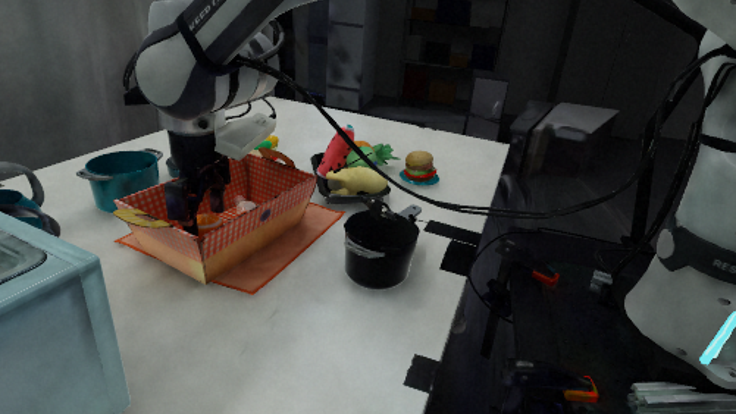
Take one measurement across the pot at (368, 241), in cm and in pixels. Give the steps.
True size ≈ 10.7 cm
Opposite edges: (345, 247), (415, 247)
Apparent size = 415 - 345 = 70 px
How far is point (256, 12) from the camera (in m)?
0.40
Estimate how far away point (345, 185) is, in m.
0.87
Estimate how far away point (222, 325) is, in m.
0.55
